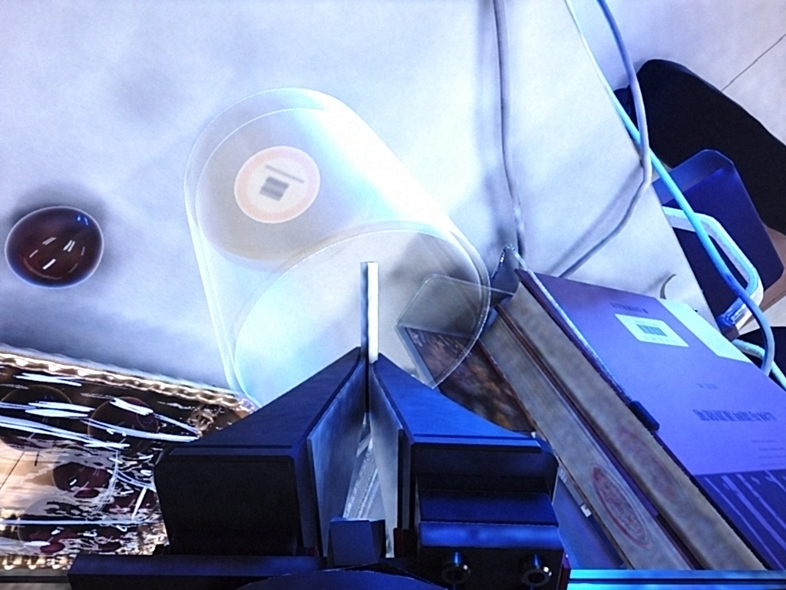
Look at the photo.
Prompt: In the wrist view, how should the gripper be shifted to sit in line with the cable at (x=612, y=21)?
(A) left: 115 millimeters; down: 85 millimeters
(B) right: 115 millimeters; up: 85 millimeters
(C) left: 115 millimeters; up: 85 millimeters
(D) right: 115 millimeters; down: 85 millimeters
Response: B

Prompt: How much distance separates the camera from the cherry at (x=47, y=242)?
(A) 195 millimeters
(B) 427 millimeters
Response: A

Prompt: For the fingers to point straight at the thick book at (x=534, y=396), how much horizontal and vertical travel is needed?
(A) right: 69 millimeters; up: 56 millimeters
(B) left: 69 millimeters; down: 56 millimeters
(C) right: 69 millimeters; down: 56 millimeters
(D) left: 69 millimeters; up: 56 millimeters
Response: C

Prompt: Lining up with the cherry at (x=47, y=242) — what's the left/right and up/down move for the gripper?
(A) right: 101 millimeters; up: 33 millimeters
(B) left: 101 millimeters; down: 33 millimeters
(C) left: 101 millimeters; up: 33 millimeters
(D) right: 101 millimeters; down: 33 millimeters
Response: C

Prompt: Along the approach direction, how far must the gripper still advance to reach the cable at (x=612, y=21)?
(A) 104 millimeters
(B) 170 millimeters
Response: B

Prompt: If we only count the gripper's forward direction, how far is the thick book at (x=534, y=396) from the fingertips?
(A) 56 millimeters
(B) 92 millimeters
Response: A

